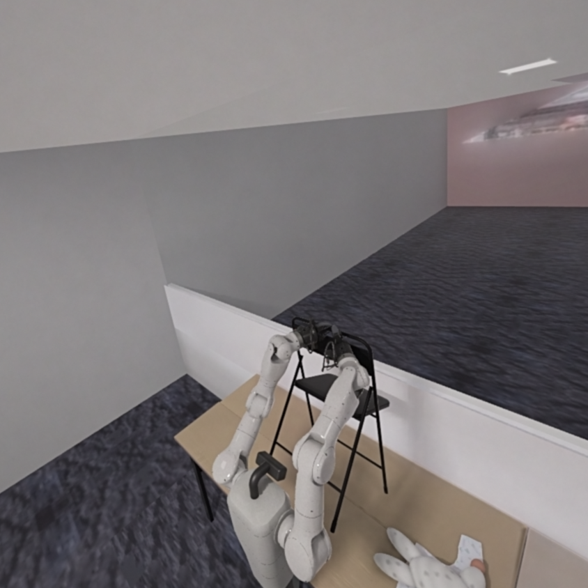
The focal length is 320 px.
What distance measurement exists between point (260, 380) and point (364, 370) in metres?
0.483

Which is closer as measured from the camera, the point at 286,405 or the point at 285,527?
the point at 285,527

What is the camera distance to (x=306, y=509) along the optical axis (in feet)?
3.539

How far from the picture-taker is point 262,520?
1149 mm

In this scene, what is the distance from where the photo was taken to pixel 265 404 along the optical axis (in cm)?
149.1

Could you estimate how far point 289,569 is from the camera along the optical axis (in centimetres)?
132.2

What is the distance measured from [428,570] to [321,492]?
76.1 centimetres

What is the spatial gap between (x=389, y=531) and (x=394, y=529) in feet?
0.089

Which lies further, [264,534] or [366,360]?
[366,360]

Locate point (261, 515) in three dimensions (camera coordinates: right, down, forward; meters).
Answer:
(-0.123, 0.786, 1.160)

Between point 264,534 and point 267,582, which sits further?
point 267,582

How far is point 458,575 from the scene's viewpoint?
154.2 cm

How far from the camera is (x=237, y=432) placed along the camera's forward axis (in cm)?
145.1

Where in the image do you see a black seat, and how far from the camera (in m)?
(368, 402), 1.495 m

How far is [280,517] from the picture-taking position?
1178 millimetres

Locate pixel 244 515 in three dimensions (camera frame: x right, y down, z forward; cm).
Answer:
(-18.4, 80.0, 117.1)

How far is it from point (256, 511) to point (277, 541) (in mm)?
122

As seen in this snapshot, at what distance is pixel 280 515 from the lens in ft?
3.872
